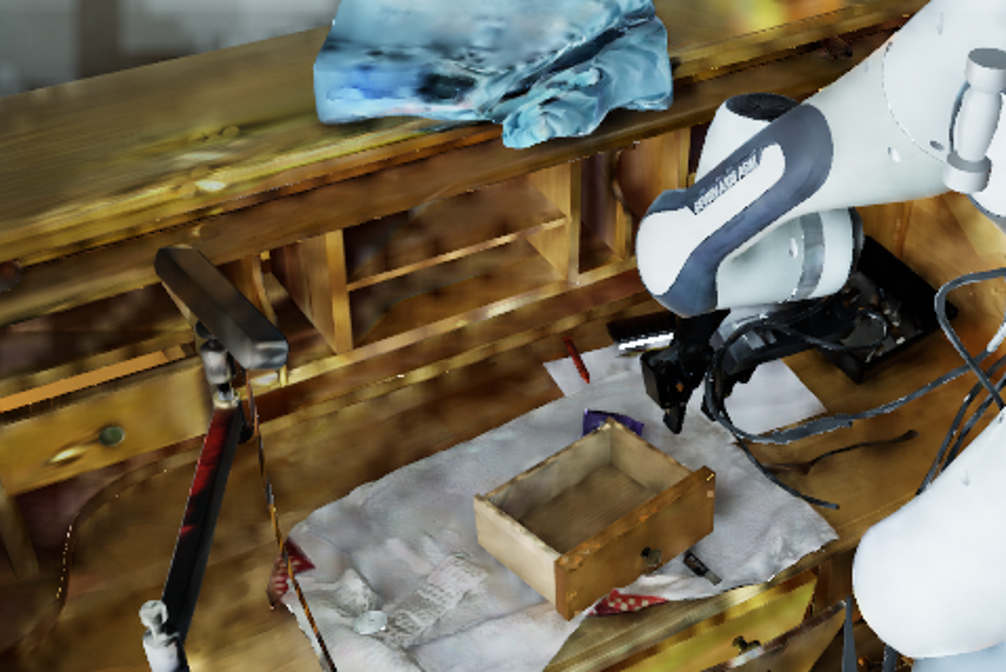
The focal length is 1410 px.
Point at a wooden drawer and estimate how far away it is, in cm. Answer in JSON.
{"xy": [632, 504], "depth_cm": 152.4}
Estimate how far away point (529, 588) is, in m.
1.440
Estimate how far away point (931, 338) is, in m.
1.768
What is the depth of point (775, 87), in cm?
154.0
